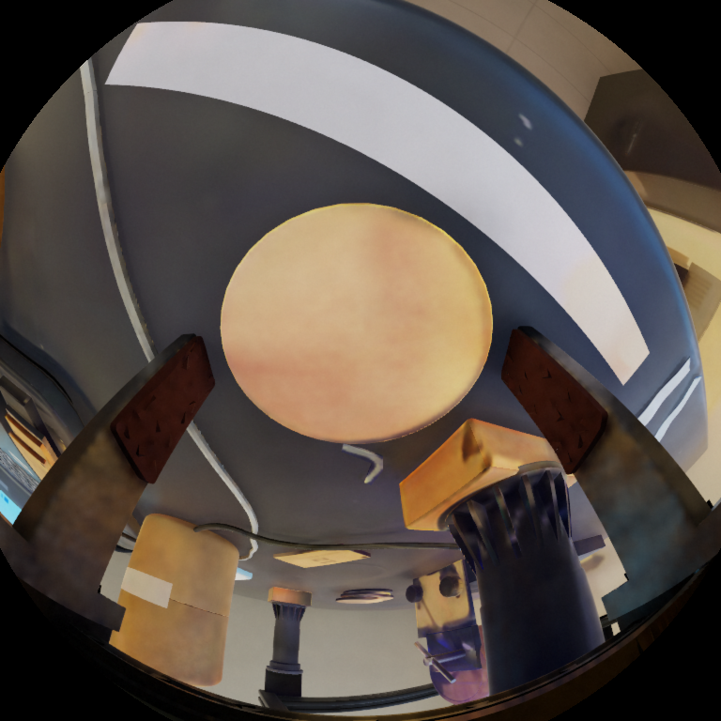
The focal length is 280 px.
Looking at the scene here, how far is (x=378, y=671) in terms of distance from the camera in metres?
0.389

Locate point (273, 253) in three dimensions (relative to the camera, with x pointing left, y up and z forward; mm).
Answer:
(19, 23, 56)

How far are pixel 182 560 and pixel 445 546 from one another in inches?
6.50

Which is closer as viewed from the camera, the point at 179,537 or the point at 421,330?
the point at 421,330

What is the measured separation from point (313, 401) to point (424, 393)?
0.106 feet

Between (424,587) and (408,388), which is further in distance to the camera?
(424,587)

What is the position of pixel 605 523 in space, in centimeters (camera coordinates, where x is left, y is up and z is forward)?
(-4.6, -3.1, 3.2)

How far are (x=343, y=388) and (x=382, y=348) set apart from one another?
0.054 feet

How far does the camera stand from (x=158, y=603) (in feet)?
0.299

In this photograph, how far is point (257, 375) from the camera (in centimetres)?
7.4

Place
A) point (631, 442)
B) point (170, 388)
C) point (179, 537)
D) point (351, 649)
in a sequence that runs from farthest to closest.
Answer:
1. point (351, 649)
2. point (179, 537)
3. point (170, 388)
4. point (631, 442)

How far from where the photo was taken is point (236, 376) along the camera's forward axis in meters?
0.074

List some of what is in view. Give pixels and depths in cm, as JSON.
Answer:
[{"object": "white cable", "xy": [122, 283], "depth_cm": 5.5}, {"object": "white strip", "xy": [294, 82], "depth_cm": 3.5}, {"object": "dark cable", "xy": [278, 542], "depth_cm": 14.2}, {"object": "wooden cylinder", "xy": [374, 303], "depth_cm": 6.3}]

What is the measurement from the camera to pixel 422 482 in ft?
0.312

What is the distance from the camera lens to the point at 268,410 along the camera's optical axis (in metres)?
0.082

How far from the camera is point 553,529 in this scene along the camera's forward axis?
61 millimetres

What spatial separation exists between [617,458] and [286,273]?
77mm

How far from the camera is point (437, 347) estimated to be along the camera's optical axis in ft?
0.231
